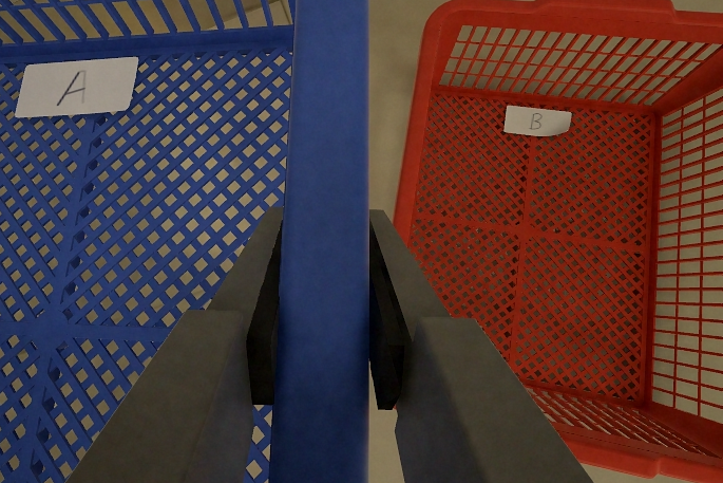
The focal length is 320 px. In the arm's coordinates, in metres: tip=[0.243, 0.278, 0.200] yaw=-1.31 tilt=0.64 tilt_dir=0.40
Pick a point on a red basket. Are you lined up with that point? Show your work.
Red basket: at (427, 74)
Spot straight below the gripper: (345, 283)
Offset right in the picture ≈ 0.067 m
Offset up in the picture ≈ 0.167 m
Picture right, in the arm's axes = (cos(yaw), sin(yaw)) = (cos(-1.31), sin(-1.31)) = (0.258, -0.966)
Picture up, in the arm's axes = (-sin(yaw), cos(yaw)) = (0.966, 0.258)
Move = offset right * picture right + offset up * picture up = 0.067 * (0.258, -0.966) + 0.167 * (0.966, 0.258) = (0.179, -0.022) m
New position = tip + move = (0.243, 0.278) + (0.179, -0.022) = (0.422, 0.256) m
Distance to move = sqrt(0.179^2 + (-0.022)^2) = 0.180 m
Lined up (within 0.02 m)? 0.180 >= 0.02, so no
